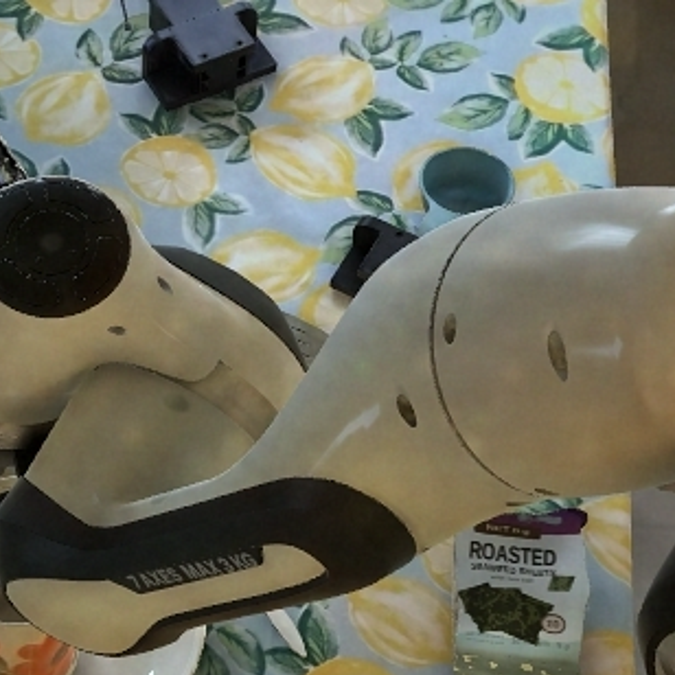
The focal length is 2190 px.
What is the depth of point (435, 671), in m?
1.432
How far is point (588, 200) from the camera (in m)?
0.748
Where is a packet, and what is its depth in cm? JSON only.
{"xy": [544, 573], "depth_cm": 143.2}
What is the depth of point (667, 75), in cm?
276.2
